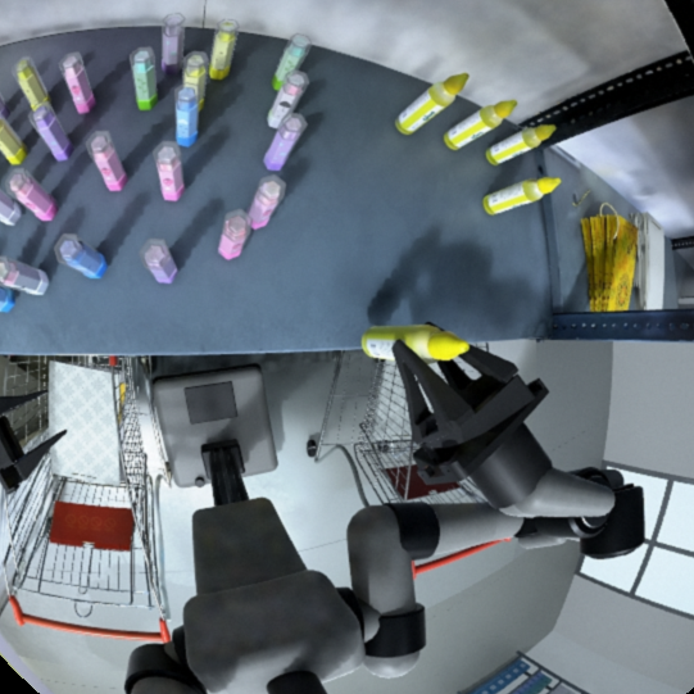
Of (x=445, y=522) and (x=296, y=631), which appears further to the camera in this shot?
(x=445, y=522)

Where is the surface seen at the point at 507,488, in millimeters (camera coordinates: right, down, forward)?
(107, 98, 199)

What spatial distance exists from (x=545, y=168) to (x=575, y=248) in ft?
0.524

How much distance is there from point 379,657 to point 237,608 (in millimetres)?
179

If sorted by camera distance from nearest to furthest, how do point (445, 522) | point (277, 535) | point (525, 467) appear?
point (525, 467), point (445, 522), point (277, 535)

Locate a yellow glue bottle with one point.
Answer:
(416,334)

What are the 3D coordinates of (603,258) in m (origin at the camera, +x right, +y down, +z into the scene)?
(0.503, -0.166, 0.514)

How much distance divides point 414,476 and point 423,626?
0.846 m

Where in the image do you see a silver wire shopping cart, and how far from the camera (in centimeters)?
(104, 536), 68.5 centimeters

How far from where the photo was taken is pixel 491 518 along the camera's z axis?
0.429 m

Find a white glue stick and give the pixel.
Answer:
(1, 203)

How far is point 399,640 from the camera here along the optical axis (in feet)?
0.986

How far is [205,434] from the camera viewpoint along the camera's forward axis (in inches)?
50.15

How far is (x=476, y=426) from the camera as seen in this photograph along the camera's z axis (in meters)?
0.200

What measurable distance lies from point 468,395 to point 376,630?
0.318 metres

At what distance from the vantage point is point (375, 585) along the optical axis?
13.57 inches

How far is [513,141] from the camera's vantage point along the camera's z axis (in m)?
0.367

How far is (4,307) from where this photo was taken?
19.1 cm

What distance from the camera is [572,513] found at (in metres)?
0.184

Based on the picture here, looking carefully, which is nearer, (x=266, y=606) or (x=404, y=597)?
(x=266, y=606)
